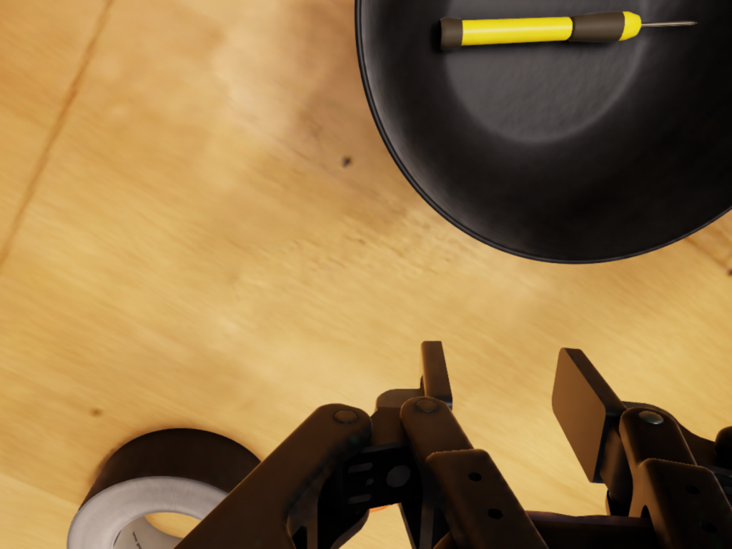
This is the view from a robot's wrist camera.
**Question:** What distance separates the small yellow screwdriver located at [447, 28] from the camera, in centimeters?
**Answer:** 21.5 cm.

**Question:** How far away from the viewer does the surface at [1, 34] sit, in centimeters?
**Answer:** 26.7 cm.

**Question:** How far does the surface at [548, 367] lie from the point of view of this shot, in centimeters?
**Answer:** 35.5 cm.

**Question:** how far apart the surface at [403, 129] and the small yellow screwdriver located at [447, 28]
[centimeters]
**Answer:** 4.5 cm.

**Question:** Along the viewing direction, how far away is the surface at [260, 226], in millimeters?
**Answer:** 310 mm.

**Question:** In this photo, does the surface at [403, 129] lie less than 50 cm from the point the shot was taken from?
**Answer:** Yes.

